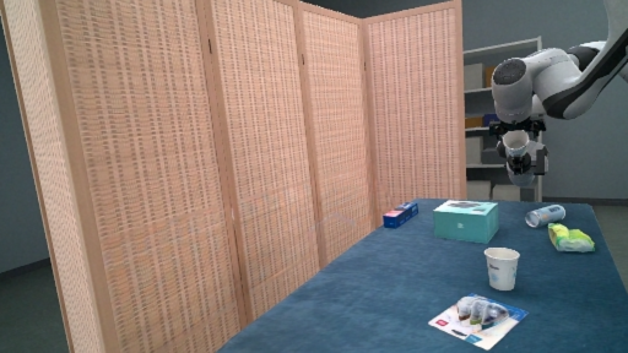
<question>Is it pixel <577, 211> or the teal green product box at pixel <471, 216> that's farther from the camera?</question>
<answer>Pixel <577, 211></answer>
<question>Can you measure the teal green product box at pixel <471, 216> to the paper cup at pixel <498, 273>? In feet, please.</question>
<answer>1ft</answer>
<question>The paper cup at pixel <498, 273> and the light blue drink can at pixel <545, 216>: which is further from the camera?</question>
<answer>The light blue drink can</answer>
<question>Which is at less depth: pixel <525, 226> or pixel <328, 60>?</question>
<answer>Pixel <525, 226></answer>
